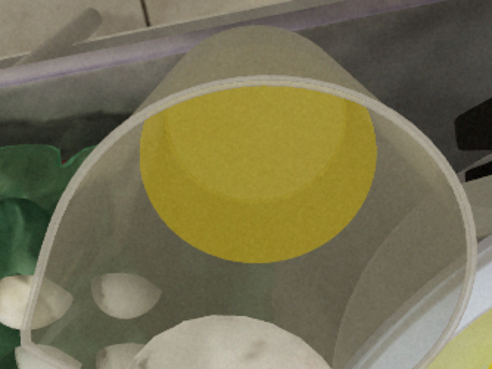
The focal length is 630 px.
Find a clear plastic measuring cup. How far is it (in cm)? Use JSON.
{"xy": [383, 235], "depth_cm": 19.3}
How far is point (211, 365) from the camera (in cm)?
9.7
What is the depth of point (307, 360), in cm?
10.3
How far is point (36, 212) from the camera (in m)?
0.363
